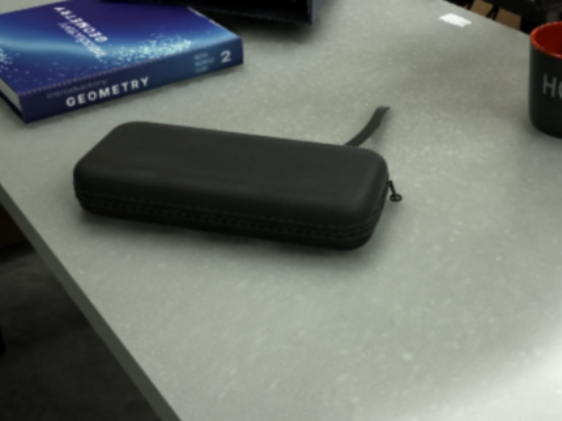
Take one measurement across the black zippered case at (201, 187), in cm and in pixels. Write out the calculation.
Actual size ~ 23.6 cm
Opposite edges: (76, 195), (389, 177)
Apparent size = sqrt((389 - 76)**2 + (195 - 177)**2) = 314 px
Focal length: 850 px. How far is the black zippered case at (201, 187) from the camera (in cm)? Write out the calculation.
Depth = focal length * actual size / apparent size = 850 * 23.6 / 314 = 63.9 cm
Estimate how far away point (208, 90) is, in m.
0.85
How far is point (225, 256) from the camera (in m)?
0.62
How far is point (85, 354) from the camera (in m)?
1.59
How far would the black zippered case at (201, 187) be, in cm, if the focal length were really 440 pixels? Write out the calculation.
Depth = focal length * actual size / apparent size = 440 * 23.6 / 314 = 33.1 cm
